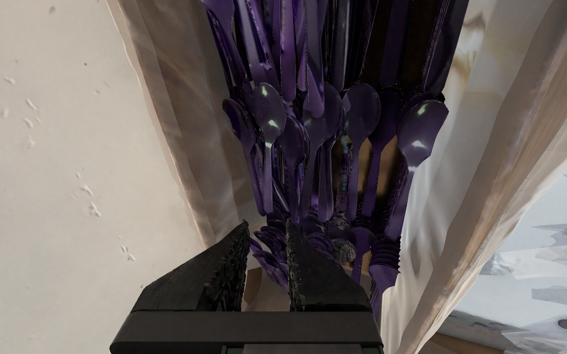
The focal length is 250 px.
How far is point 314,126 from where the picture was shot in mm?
207

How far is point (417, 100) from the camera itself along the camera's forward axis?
0.175m

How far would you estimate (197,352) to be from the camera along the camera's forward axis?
6.4 centimetres

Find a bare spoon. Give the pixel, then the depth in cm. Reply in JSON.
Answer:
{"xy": [269, 128], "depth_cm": 21.6}

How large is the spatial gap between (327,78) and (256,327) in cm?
23.6

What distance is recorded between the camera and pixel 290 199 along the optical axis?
0.875 feet

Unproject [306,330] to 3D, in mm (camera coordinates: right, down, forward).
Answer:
(6, 40, 64)

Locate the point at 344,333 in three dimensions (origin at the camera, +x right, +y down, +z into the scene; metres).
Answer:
(0.016, 0.041, 0.064)

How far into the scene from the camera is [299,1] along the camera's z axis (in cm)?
14.8

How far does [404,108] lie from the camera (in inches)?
7.14

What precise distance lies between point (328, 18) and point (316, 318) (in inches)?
8.31

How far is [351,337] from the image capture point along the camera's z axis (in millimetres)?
63

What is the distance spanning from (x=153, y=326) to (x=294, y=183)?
0.627 feet

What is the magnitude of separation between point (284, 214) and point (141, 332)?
0.257 metres

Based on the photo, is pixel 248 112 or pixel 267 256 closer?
pixel 248 112

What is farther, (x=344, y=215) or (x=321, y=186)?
(x=344, y=215)

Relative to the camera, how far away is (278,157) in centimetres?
30.1

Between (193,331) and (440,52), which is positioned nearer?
(193,331)
